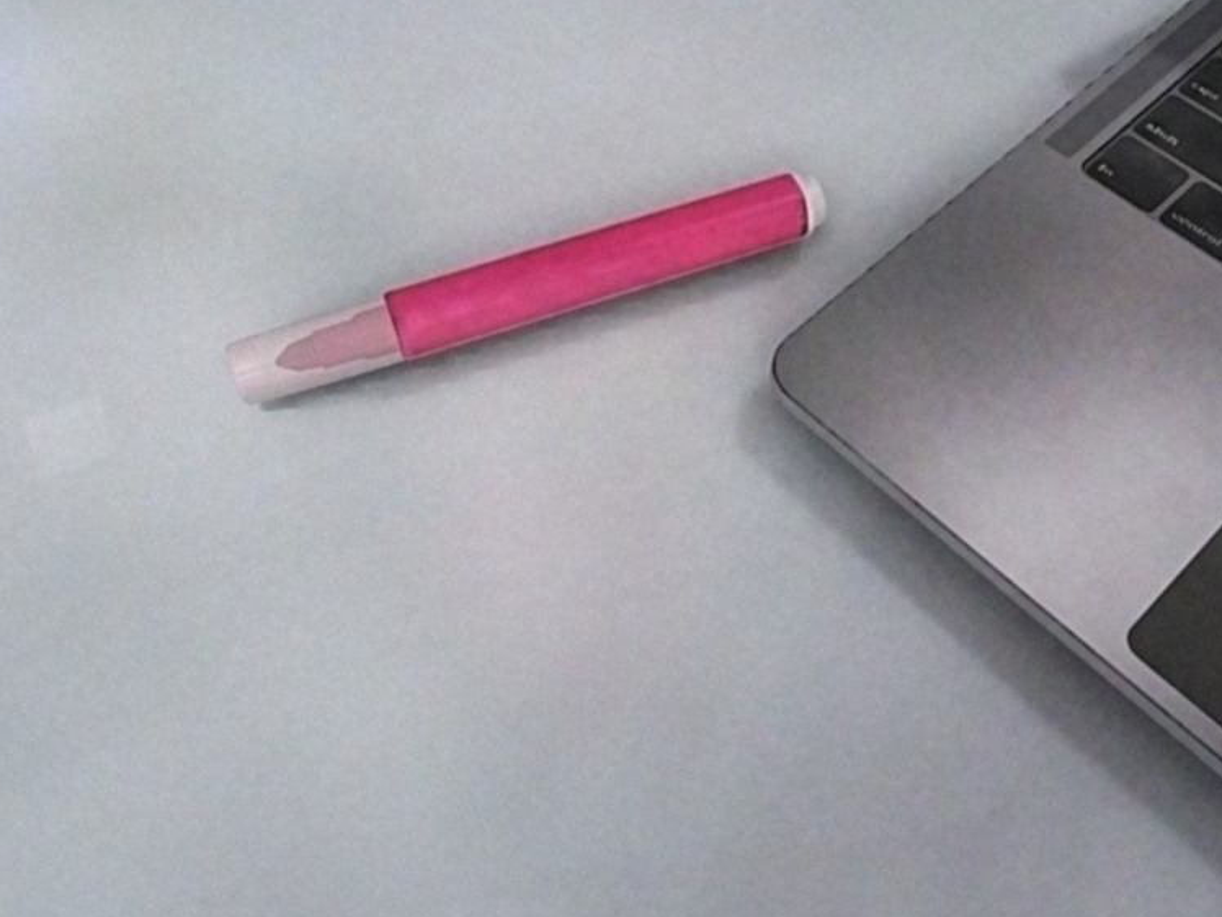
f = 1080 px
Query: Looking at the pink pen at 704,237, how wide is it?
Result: 14 mm
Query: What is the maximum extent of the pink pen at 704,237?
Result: 95 mm
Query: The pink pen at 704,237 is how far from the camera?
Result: 226 mm
